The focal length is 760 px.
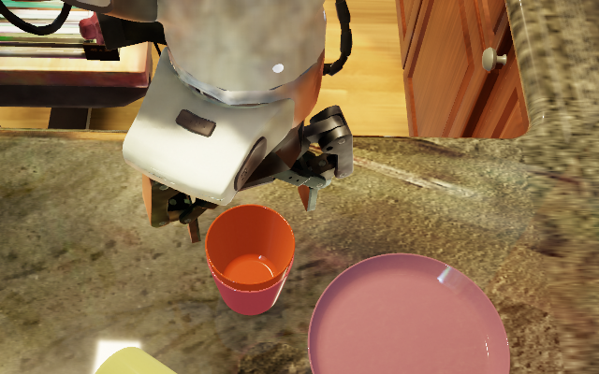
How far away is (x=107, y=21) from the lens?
46.9 cm

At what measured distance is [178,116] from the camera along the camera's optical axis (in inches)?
15.85

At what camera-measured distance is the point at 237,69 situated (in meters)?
0.381

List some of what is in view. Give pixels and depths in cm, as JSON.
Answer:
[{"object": "pinkish-red cup", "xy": [236, 300], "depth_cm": 67.7}, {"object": "orange cup", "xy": [255, 232], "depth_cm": 70.3}]

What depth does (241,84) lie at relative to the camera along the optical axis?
0.388 m

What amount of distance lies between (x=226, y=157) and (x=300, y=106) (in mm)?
57

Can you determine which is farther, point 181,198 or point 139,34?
point 181,198

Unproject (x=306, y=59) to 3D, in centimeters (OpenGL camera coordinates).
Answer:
(0.4, 6.6, -39.5)

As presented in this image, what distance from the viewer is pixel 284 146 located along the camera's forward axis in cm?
47.1

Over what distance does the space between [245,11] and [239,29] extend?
0.47 inches

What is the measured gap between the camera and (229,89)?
1.283 feet

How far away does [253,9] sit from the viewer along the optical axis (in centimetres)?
34.2

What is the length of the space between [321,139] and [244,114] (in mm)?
130

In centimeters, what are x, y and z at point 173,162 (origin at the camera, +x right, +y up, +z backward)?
(-6.5, 1.3, -39.7)

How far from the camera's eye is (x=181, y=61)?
0.396m

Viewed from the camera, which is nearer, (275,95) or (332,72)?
(275,95)

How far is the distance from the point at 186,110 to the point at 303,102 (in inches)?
2.59
